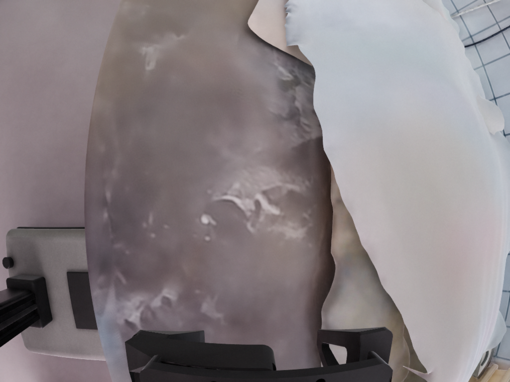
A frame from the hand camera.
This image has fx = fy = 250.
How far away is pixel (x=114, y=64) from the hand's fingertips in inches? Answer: 11.8
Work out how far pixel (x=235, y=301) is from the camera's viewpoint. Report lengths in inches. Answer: 8.8
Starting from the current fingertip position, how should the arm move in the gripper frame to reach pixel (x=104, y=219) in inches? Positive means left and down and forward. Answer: +5.6, -3.6, +0.6
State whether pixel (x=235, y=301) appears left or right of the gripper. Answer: left
